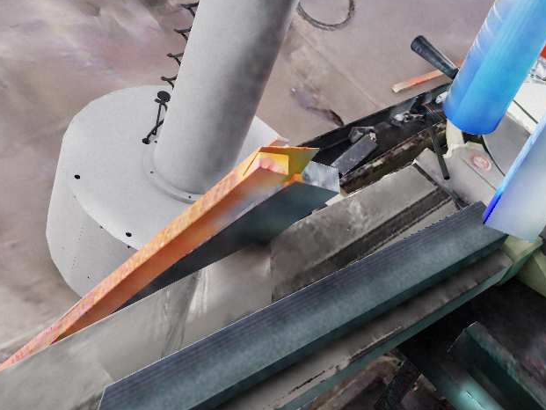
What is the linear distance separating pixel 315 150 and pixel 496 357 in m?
0.327

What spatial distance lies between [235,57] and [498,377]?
83.1cm

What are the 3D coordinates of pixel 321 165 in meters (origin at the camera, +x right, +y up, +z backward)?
(0.043, 0.035, -0.838)

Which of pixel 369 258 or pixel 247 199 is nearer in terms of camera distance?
pixel 247 199

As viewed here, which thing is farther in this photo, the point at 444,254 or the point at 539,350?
the point at 539,350

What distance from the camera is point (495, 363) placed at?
962mm

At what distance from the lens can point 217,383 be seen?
0.772m

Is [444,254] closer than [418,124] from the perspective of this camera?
Yes

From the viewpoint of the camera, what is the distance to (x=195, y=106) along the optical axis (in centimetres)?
169.8

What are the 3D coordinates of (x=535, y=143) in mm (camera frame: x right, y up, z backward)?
(172, 40, -608)

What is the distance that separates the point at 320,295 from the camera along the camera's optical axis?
875 mm

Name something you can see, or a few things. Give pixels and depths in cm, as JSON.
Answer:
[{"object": "dark grey profile", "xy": [230, 356], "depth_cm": 79.5}]

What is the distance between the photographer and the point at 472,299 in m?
1.075

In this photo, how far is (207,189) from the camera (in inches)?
72.38

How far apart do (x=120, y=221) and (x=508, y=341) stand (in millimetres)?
901

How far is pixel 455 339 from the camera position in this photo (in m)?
1.024

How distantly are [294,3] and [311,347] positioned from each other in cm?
86.2

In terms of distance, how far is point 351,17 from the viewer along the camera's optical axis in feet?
9.069
